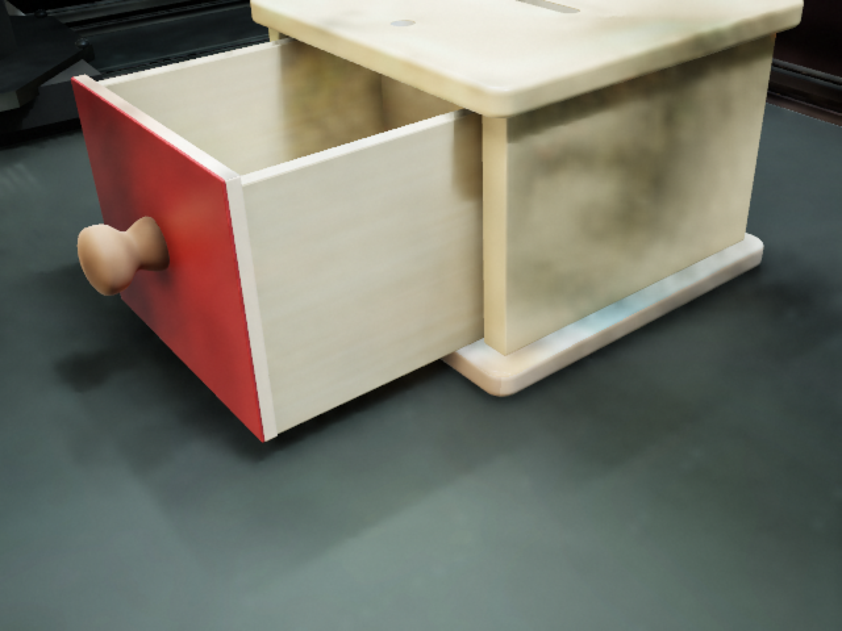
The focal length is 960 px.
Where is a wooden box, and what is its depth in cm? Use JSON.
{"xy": [529, 126], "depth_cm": 29.2}
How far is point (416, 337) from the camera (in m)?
0.318
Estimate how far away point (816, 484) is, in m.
0.288
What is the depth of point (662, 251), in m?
0.364
